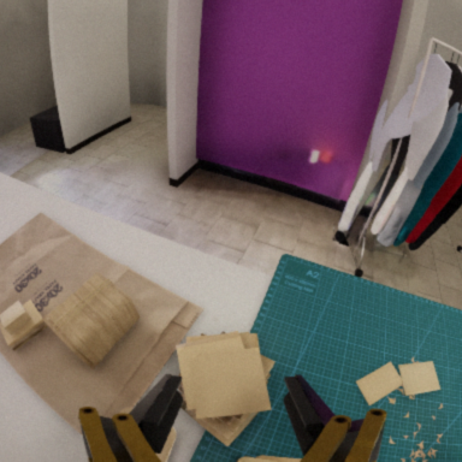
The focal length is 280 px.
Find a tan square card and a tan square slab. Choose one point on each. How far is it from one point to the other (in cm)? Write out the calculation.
Tan square card: pixel (244, 384), depth ≈ 20.8 cm
Tan square slab: pixel (236, 335), depth ≈ 24.9 cm
Gap in the image plane ≈ 3.0 cm
Depth gap = 24.9 − 20.8 = 4.1 cm
Total distance = √(gap in the image plane² + depth gap²) = √(3.0² + 4.1²) = 5.1 cm
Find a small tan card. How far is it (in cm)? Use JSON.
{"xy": [384, 381], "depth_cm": 24.7}
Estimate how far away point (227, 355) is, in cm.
22.9
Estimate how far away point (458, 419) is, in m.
0.201
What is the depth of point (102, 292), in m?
0.251
